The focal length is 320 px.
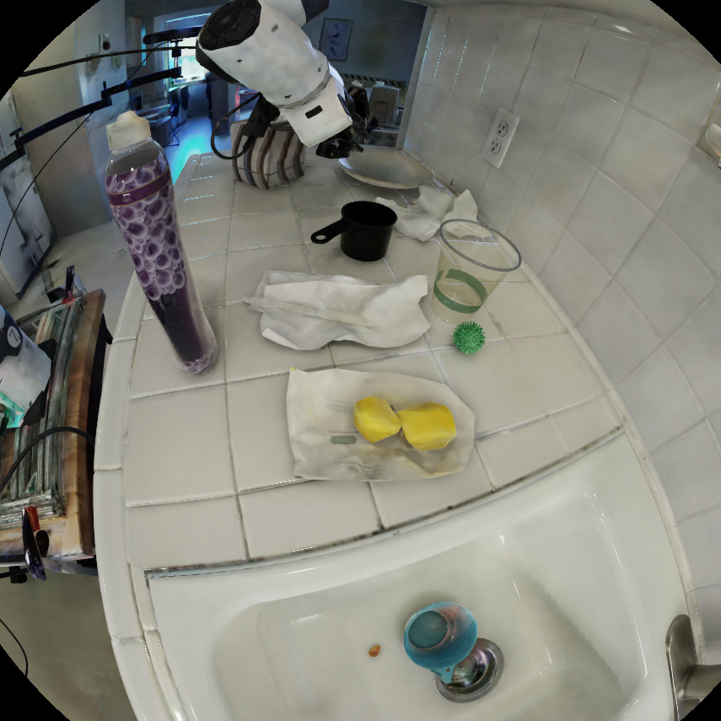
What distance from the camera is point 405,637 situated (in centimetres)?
27.3

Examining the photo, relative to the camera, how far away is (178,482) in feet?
0.76

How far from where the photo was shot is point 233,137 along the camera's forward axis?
1.610 ft

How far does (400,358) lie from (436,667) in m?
0.39

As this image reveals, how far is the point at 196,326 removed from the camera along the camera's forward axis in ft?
0.79

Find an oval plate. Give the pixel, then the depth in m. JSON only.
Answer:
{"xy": [400, 174], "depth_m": 0.647}

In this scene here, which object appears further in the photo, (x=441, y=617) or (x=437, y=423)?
(x=441, y=617)

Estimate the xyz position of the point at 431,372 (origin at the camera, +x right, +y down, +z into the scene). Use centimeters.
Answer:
(7.5, 1.2, 33.3)

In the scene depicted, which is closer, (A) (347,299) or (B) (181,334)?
(B) (181,334)

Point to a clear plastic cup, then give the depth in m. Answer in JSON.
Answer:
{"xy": [459, 272], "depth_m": 0.304}

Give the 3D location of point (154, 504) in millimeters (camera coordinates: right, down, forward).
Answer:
(-180, 122, 217)

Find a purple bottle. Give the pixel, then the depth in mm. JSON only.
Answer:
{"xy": [175, 305], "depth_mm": 210}

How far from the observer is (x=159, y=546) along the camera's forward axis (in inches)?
7.68

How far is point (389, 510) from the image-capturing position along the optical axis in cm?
24.3

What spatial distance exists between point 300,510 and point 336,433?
0.08 m

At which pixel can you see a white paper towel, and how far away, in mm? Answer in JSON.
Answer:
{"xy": [393, 319], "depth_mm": 362}

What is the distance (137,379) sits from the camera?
11.10 inches

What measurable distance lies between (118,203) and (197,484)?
222 mm

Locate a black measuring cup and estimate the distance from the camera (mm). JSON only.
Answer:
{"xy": [362, 217], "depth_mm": 442}

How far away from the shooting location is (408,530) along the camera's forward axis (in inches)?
9.26

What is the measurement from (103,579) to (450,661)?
391 millimetres

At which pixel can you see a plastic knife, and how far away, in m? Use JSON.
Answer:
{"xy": [264, 302], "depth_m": 0.358}

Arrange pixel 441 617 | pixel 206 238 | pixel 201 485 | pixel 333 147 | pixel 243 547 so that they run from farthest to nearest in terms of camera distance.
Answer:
pixel 206 238 → pixel 333 147 → pixel 441 617 → pixel 201 485 → pixel 243 547
